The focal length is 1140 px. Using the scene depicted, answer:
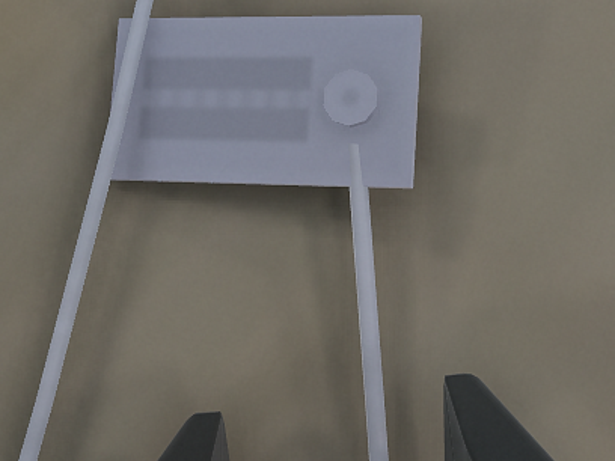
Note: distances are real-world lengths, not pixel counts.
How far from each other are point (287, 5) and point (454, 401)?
0.067 m

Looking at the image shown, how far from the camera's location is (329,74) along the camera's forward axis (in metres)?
0.133

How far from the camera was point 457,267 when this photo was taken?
0.138 meters

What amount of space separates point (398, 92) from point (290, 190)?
2.0cm

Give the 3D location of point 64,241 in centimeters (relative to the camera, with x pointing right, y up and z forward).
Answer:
(-3.0, -0.1, 14.1)

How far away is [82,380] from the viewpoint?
13.6 cm

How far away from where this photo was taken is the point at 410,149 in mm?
130

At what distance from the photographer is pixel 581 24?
14.6 centimetres

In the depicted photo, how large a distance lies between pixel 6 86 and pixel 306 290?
0.047m

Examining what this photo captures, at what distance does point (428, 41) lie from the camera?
5.77 inches

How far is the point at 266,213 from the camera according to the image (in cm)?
14.1

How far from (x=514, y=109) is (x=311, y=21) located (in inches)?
1.14

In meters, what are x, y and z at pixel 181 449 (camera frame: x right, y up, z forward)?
(-0.011, -0.019, 0.102)

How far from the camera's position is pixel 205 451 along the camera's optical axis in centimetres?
10.2
